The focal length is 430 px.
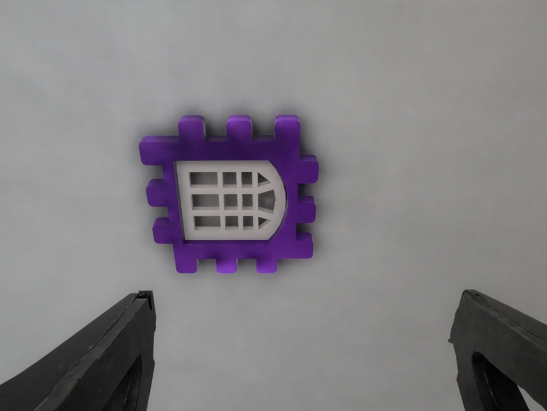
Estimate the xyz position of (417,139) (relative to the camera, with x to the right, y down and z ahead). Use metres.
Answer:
(0.042, -0.019, 0.126)

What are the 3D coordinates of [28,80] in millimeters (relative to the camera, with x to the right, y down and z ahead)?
(-67, -34, 115)

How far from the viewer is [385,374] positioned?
17.9 cm

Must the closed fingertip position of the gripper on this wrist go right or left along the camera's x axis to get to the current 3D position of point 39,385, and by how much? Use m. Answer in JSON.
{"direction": "left", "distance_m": 0.039}

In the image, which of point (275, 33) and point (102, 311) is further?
point (102, 311)

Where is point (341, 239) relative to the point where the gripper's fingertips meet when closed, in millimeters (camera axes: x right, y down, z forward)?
(16, -14, 44)

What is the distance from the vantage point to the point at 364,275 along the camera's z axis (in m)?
0.152

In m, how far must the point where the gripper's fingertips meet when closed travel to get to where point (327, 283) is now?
0.055

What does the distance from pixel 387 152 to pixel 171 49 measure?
0.224 ft

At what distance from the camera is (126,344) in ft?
0.259

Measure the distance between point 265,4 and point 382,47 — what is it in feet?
0.107

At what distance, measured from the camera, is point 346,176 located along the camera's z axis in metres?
0.132

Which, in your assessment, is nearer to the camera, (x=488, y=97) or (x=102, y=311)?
(x=488, y=97)

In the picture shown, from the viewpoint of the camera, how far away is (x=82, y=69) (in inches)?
4.48

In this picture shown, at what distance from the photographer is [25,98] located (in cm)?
11.8

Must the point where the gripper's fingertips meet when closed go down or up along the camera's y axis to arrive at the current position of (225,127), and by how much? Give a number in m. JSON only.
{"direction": "up", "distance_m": 0.048}

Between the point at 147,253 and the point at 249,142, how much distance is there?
0.184 ft

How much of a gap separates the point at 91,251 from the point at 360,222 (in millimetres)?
92

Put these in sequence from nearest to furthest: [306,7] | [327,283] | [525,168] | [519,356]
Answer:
[519,356] → [306,7] → [525,168] → [327,283]

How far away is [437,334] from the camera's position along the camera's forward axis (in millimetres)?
168

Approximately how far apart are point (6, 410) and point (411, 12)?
0.116 meters

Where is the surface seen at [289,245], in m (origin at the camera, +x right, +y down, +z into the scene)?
(0.005, 0.013, 0.138)

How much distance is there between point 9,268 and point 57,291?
1.8cm

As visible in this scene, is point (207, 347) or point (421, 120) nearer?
point (421, 120)

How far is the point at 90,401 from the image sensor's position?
0.205 ft

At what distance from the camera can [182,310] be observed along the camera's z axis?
15.9 cm

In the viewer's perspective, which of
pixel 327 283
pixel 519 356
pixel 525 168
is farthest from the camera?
pixel 327 283
